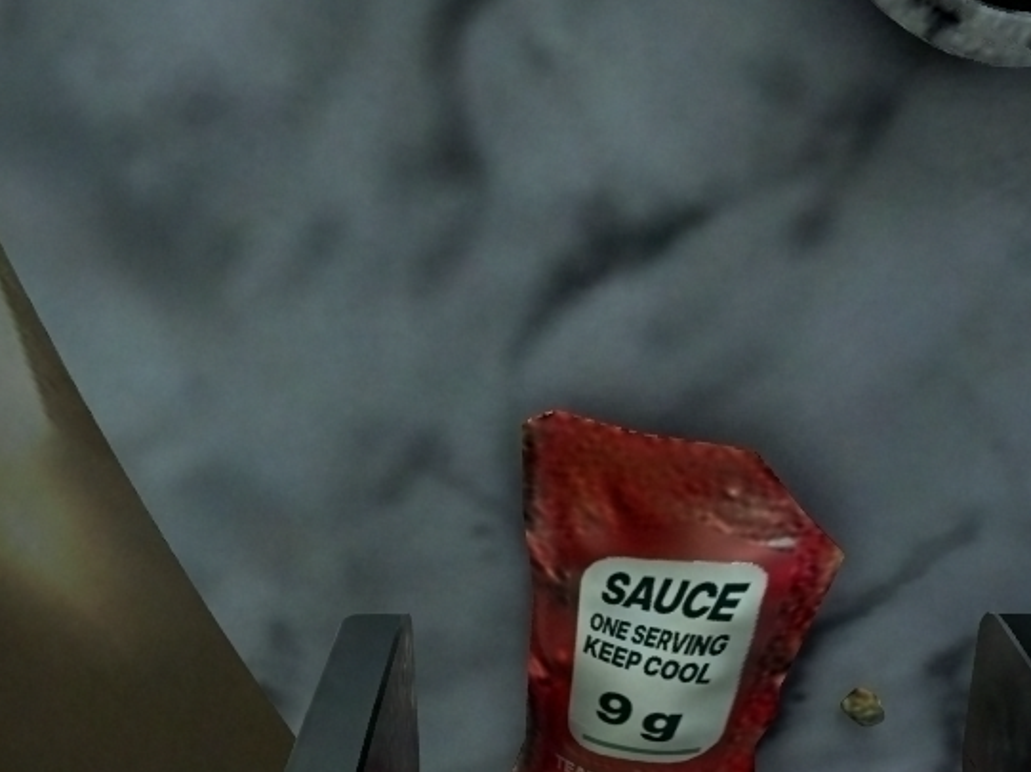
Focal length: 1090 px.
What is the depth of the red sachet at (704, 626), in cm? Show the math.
Real size ≈ 3.6 cm
Edge pixels: (532, 618), (805, 631)
Size in the image = √((805 − 532)² + (631 − 618)²) = 273 px
Depth = focal length × real size / size in the image = 1090 × 3.6 / 273 = 14.4 cm
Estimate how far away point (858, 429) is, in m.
0.134
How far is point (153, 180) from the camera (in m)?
0.119
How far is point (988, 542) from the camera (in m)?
0.143
